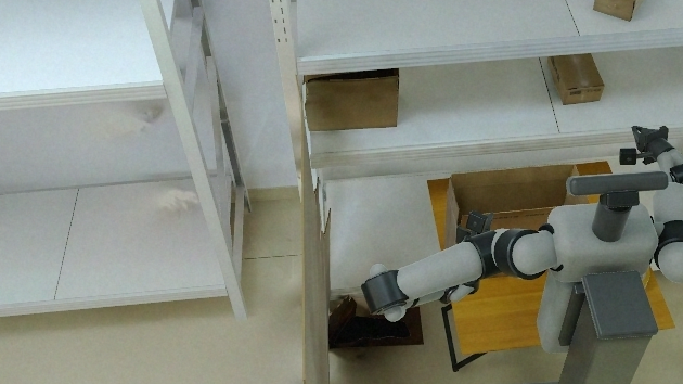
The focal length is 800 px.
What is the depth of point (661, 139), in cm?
206.9
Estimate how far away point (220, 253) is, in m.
2.518
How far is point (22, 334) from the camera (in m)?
2.797
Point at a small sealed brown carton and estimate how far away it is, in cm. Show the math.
Location: (581, 78)
Opposite edges: (554, 84), (598, 71)
Apparent size = √((598 - 554)² + (84 - 71)²) = 46 px
Physical size ≈ 13.0 cm
Distance = focal length · physical size / apparent size = 800 · 13.0 / 46 = 226.1 cm
